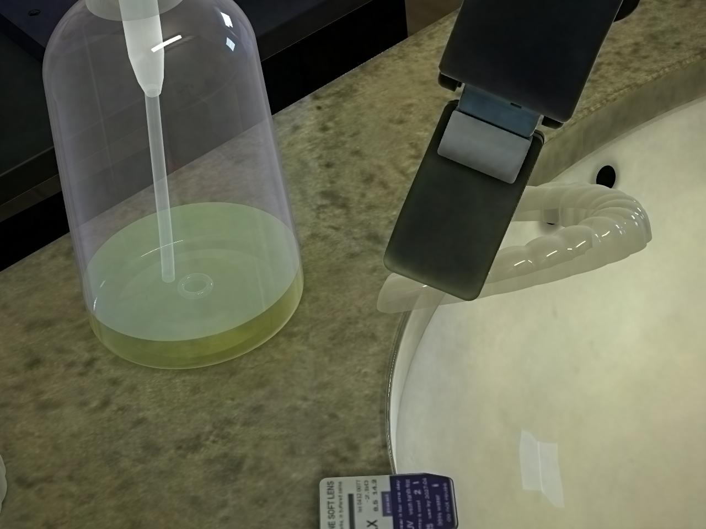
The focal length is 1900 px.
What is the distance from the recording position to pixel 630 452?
0.787 meters

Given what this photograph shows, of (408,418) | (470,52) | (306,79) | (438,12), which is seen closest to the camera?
(470,52)

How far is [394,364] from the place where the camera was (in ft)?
2.219

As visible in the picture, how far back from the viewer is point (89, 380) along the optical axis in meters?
0.682

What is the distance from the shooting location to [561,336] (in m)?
0.793

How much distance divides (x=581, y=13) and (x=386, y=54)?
48.7 centimetres

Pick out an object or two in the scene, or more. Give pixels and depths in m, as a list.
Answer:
- clear soap dispenser bottle (168, 153): 0.621 m
- dental retainer (588, 209): 0.418 m

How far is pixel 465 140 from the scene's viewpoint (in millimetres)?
376

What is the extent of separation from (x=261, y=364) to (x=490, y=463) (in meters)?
0.115

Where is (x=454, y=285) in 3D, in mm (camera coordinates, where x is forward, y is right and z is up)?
(393, 21, -4)

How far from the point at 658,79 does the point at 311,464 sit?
25.7 centimetres

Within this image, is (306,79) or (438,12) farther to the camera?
(438,12)

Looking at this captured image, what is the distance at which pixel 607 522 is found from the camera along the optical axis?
762 millimetres

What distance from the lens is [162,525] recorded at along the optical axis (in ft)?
2.048

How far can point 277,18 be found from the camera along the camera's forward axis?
2.841 ft

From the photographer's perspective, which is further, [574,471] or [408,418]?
[574,471]

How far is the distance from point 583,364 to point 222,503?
22.0 centimetres

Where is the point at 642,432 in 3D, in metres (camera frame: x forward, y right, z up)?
(0.794, 0.121, -0.071)
